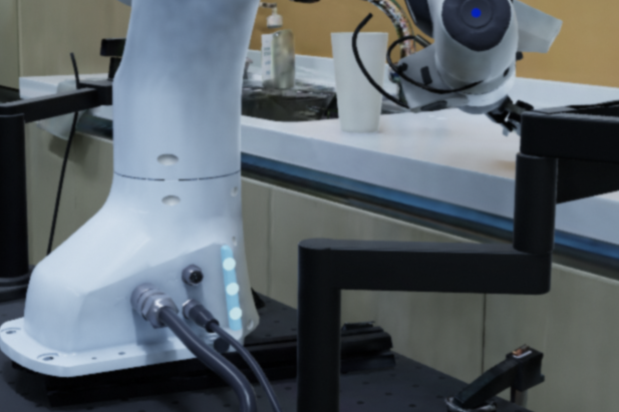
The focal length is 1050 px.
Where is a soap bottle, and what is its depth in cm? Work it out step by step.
Position in the image: (272, 54)
Edges: (277, 31), (279, 87)
Size in the image = sqrt((279 - 277)**2 + (87 - 31)**2) = 56 px
Real size ~ 12.7 cm
Depth = focal length * real size / size in the image = 1050 * 12.7 / 56 = 238.1 cm
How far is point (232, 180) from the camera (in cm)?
91.0
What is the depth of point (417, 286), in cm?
60.9
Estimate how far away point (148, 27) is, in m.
0.843
